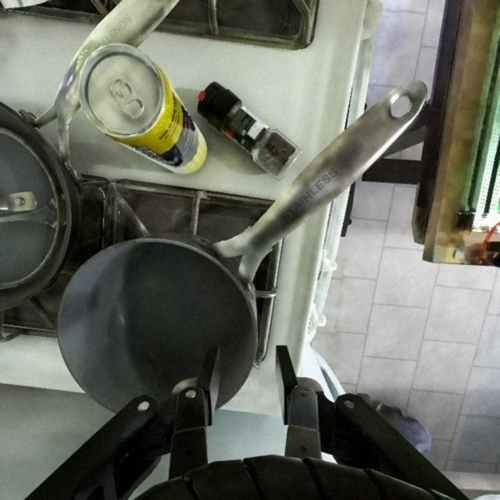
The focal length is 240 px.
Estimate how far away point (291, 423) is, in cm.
9.2
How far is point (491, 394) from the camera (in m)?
1.352
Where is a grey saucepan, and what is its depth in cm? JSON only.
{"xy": [161, 331], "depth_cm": 28.3}
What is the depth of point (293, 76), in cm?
27.8
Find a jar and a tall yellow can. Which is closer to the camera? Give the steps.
Jar: at (285, 151), depth ≈ 25.0 cm
Tall yellow can: at (140, 116), depth ≈ 15.1 cm
Compare the depths: 15.1 < 25.0
Closer to the camera: tall yellow can
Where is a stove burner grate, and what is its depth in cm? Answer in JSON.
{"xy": [164, 25], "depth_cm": 26.6}
